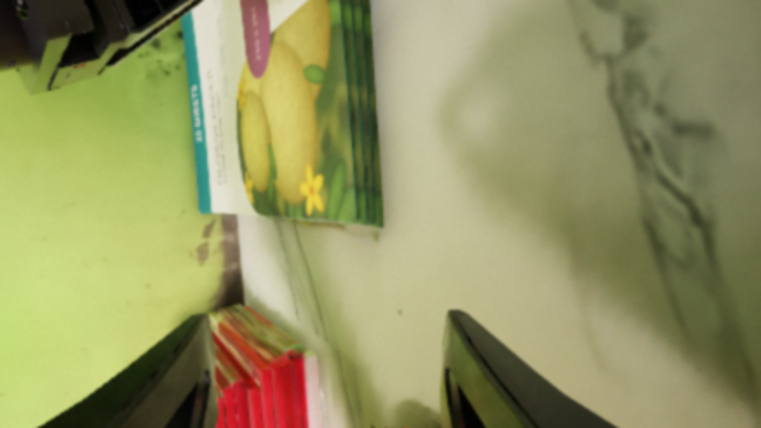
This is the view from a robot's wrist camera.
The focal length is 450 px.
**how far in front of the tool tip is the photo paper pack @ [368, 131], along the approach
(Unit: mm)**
156 millimeters

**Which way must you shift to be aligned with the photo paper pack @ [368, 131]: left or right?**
Right

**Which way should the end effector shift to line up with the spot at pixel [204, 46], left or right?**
Left

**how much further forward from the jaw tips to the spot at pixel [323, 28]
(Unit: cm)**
18.3 centimeters

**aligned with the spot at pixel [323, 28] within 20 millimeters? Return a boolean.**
False

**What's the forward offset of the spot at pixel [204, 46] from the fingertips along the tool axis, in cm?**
41.8 centimeters

